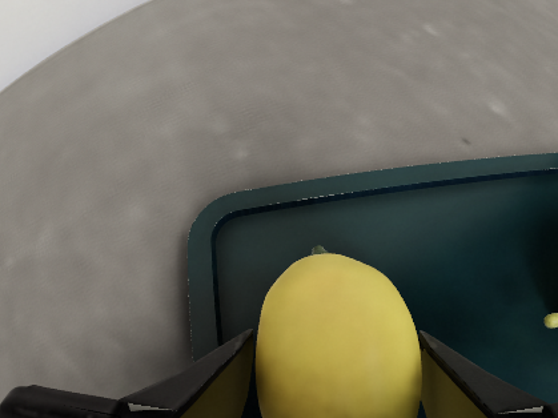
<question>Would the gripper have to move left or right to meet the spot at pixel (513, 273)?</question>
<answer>right</answer>
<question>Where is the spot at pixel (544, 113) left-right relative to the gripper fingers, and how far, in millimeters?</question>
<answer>132 mm to the right</answer>
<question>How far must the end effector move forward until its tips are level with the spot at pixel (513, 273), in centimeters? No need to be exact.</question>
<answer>around 4 cm</answer>
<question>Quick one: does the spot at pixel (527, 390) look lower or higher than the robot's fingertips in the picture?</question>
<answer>lower</answer>
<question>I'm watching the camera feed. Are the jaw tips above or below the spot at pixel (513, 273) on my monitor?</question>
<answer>below</answer>
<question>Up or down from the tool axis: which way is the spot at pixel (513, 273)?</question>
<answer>up</answer>
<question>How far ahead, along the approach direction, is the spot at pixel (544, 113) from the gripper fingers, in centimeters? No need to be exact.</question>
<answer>around 12 cm</answer>
